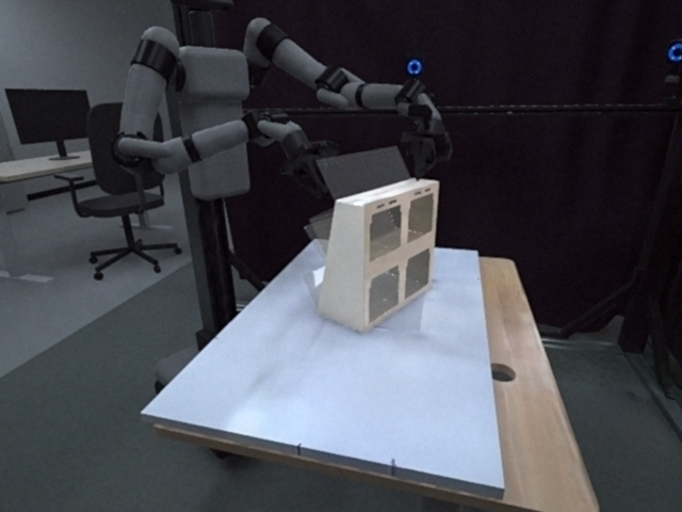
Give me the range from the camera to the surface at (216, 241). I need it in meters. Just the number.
1.38
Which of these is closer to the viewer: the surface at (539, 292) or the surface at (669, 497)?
surface at (669, 497)
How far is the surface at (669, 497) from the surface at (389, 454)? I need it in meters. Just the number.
1.21
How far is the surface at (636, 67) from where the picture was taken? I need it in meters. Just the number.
1.64
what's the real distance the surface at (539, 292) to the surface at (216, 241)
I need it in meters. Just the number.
1.59
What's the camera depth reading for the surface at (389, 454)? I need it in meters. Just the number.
0.50
